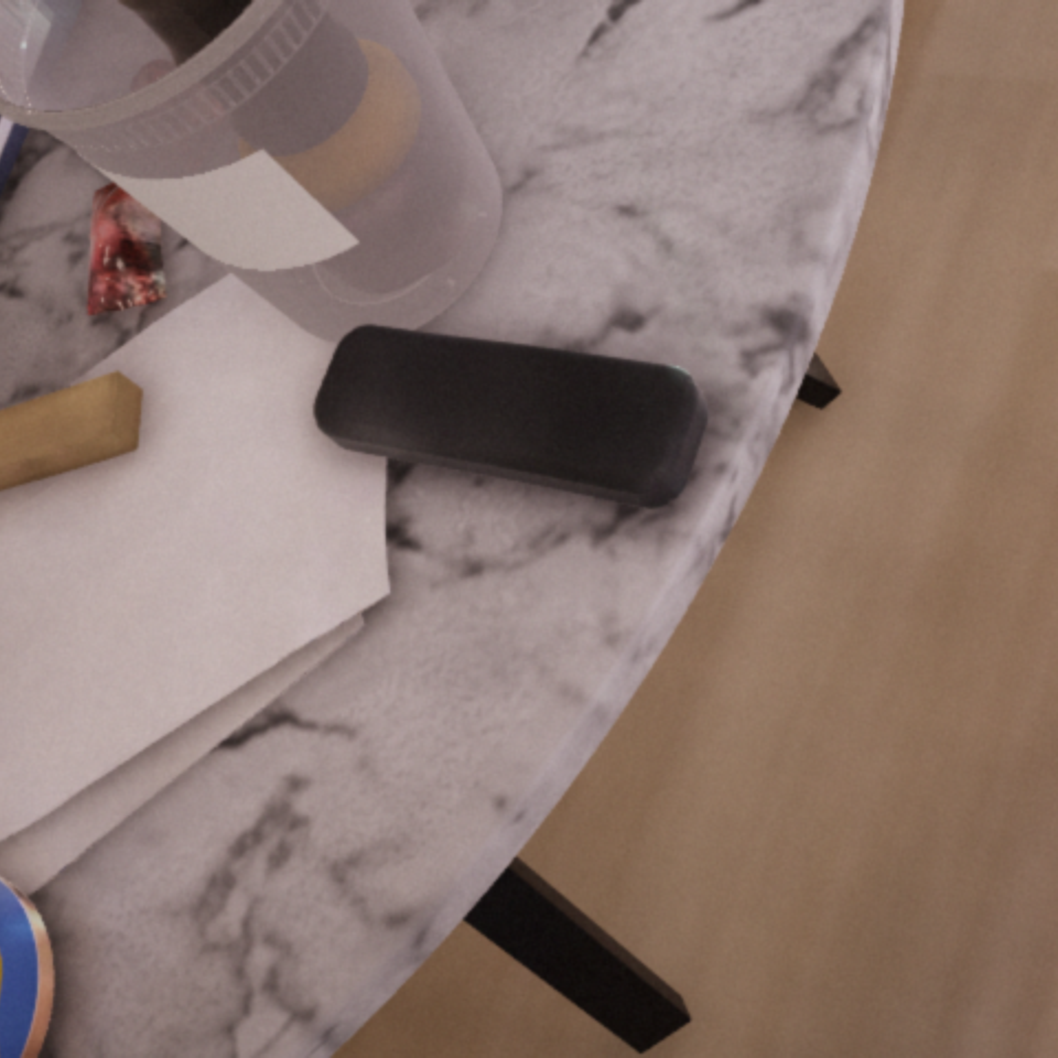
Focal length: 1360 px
Between the black rounded block located at (611, 444) and the sachet, the nearer to the camera turns out to be the black rounded block.
The wooden block located at (100, 411) and the black rounded block located at (611, 444) sit about 19 cm from each other.
The width of the black rounded block located at (611, 444) is 4 cm.
The camera sees the wooden block located at (100, 411) at a depth of 46 cm.
